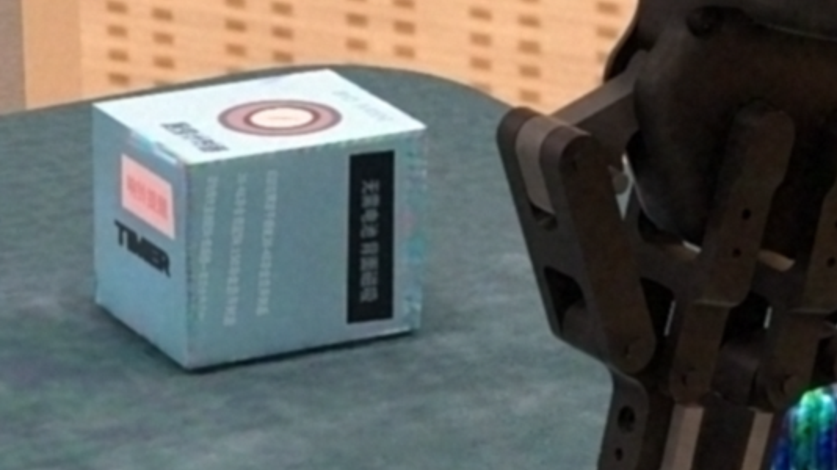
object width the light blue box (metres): 0.11
